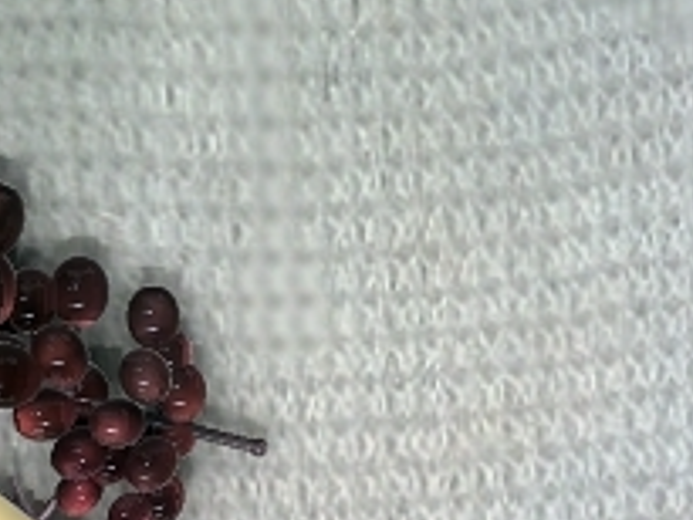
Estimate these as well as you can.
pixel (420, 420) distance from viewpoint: 461 millimeters
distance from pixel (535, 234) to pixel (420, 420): 56 millimeters
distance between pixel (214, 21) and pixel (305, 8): 23 millimeters
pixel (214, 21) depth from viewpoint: 444 millimeters
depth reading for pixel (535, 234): 451 millimeters
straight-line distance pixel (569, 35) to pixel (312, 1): 63 millimeters
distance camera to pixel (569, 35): 441 millimeters
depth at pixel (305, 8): 443 millimeters
